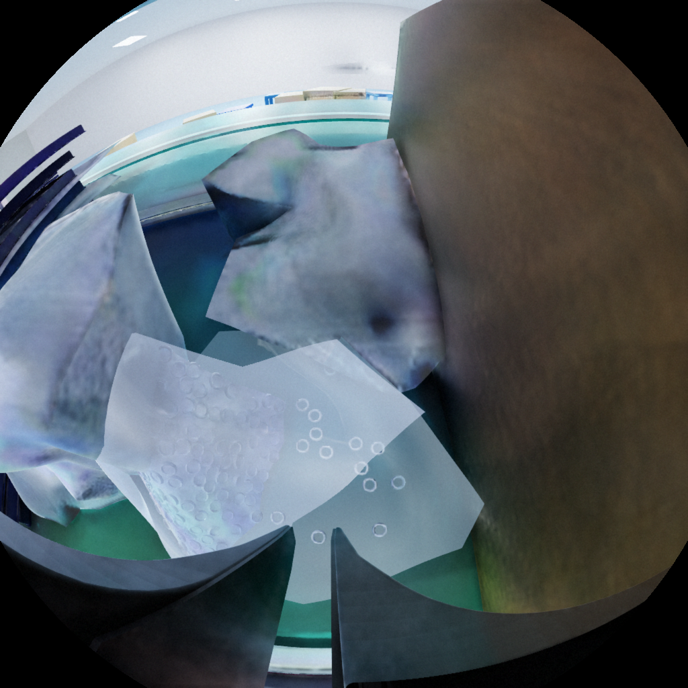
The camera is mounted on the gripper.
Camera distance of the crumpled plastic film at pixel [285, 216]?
~179 mm
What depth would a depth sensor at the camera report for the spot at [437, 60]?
~90 mm
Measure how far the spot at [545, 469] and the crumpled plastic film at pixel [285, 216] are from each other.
~206 mm
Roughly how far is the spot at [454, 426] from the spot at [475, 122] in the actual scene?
~154 mm
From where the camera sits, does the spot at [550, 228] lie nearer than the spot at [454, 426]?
Yes
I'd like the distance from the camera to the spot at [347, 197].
~152 mm
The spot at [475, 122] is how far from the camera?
~82 mm
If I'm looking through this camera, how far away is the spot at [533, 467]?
~74 mm
